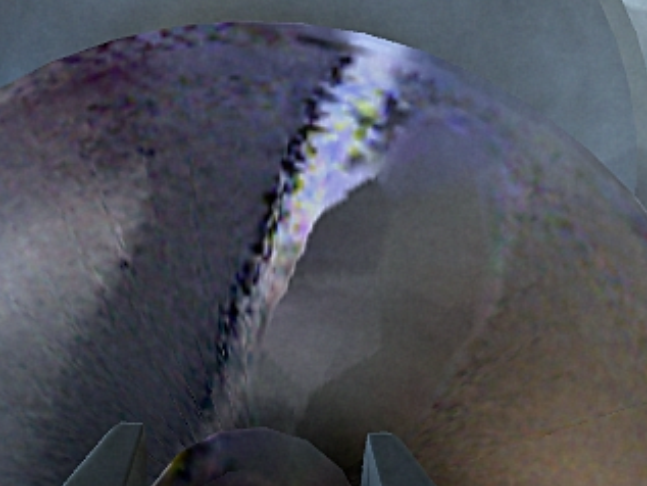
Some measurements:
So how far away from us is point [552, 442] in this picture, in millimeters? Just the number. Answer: 120
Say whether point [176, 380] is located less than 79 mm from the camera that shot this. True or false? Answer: false
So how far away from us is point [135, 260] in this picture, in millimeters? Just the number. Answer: 118
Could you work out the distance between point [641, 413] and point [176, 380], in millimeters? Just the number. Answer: 54
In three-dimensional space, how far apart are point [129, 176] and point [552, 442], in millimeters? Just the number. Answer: 58
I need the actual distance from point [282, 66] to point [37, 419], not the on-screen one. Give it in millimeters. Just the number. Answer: 51
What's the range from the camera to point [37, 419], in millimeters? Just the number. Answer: 115
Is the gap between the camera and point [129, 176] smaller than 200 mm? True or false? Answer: true
